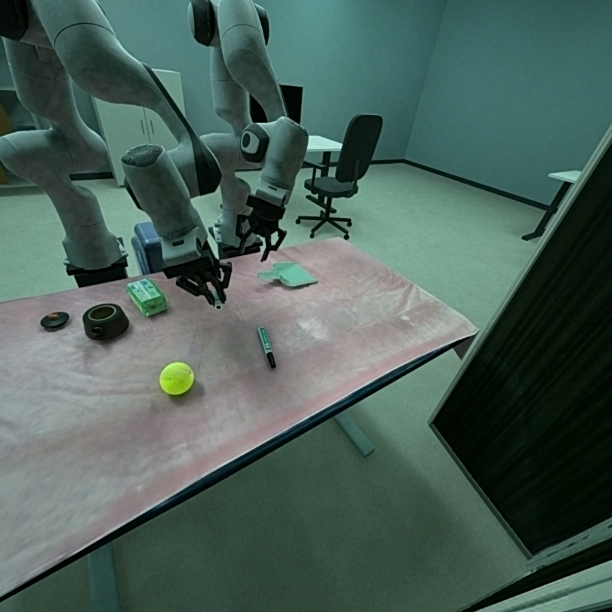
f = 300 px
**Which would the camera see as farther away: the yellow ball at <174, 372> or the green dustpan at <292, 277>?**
the green dustpan

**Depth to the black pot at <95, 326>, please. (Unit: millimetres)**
726 millimeters

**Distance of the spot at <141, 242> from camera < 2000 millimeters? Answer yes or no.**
yes

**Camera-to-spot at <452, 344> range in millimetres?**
885 millimeters

